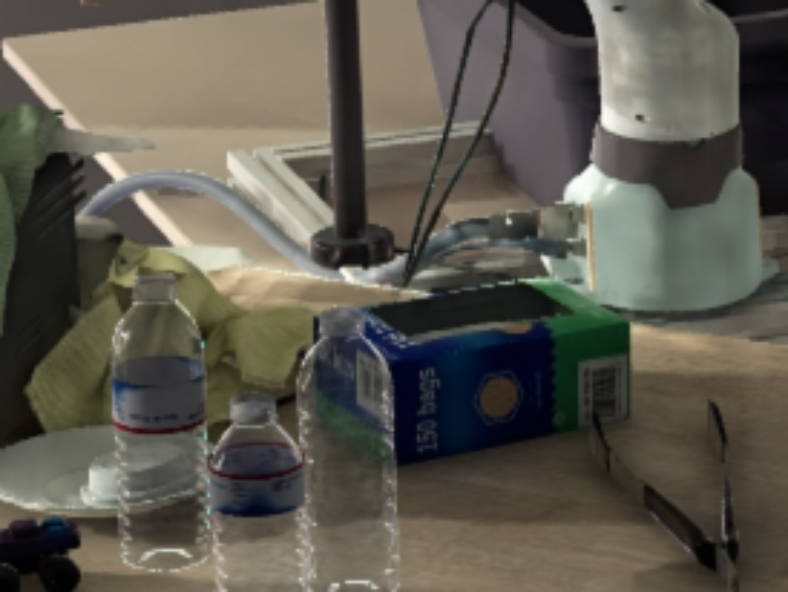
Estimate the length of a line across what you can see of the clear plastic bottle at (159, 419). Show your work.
Physical span ≈ 18.7 cm
Edges: (156, 302), (165, 571)
Span in pixels = √((165 - 156)² + (571 - 302)²) = 269 px
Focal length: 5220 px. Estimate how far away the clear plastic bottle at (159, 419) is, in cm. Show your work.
Depth = focal length · physical span / span in pixels = 5220 · 18.7 / 269 = 362.9 cm
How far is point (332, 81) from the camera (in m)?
4.380
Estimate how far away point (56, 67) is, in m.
5.146
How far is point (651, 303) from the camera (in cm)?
423.8
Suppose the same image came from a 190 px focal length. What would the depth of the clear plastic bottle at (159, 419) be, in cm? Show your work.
Depth = focal length · physical span / span in pixels = 190 · 18.7 / 269 = 13.2 cm
